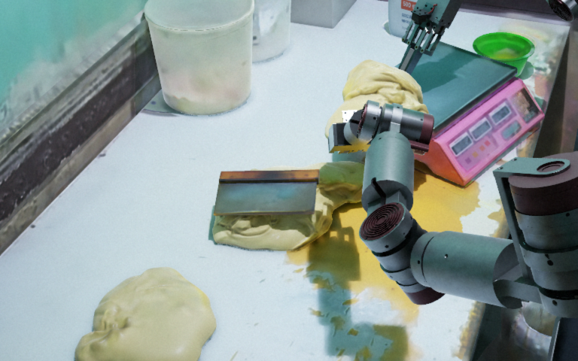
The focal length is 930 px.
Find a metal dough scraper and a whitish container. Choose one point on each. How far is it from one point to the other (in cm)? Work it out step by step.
Metal dough scraper: pixel (276, 186), depth ~ 183.7 cm
Whitish container: pixel (211, 67), depth ~ 213.1 cm
Gap in the image plane ~ 31.4 cm
Depth gap = 213.1 - 183.7 = 29.4 cm
Total distance = sqrt(gap in the image plane**2 + depth gap**2) = sqrt(31.4**2 + 29.4**2) = 43.0 cm
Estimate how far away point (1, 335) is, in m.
1.631
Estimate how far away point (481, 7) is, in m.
2.622
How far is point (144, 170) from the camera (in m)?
2.038
